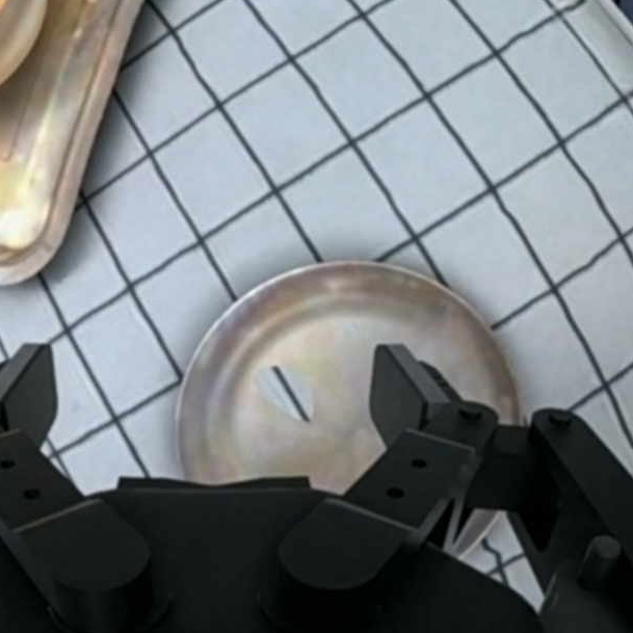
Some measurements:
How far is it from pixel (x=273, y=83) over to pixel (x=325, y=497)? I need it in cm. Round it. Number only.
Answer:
20
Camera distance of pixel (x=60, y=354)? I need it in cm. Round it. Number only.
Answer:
25
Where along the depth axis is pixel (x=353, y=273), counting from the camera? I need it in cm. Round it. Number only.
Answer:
22
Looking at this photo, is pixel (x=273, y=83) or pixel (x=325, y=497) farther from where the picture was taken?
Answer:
pixel (x=273, y=83)
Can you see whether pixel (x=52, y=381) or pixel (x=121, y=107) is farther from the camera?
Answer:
pixel (x=121, y=107)
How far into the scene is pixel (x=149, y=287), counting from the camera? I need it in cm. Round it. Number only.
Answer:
24
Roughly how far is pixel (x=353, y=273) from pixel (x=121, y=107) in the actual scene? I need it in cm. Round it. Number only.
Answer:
13
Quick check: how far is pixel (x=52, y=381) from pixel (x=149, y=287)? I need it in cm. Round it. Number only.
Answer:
11
